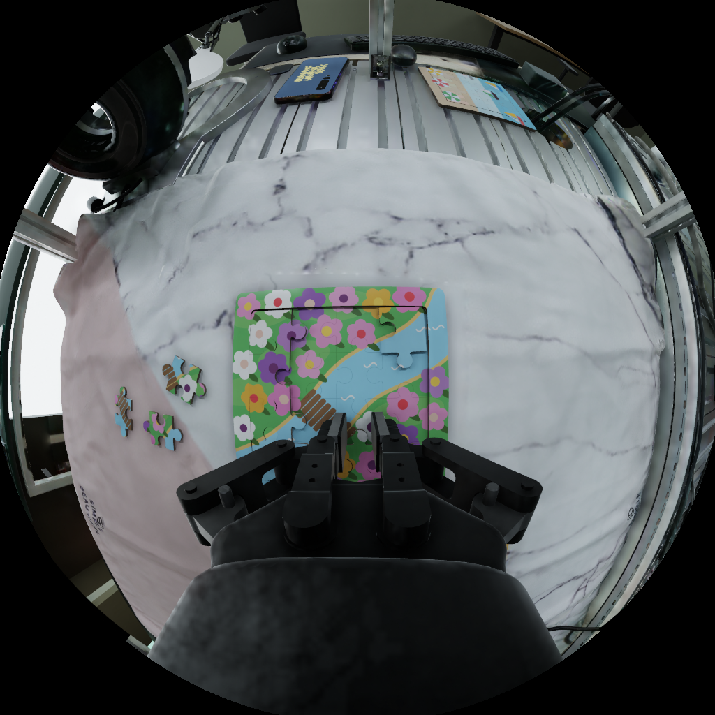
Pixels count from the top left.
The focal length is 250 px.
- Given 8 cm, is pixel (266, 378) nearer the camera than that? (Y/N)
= N
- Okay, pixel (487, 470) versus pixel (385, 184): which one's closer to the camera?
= pixel (487, 470)
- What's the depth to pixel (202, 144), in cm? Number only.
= 18.4
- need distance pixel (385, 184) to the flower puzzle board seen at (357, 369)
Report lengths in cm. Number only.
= 15.5
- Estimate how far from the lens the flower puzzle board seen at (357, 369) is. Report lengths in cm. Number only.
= 16.3
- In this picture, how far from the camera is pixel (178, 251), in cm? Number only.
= 17.4
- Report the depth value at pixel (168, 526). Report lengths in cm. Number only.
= 15.7
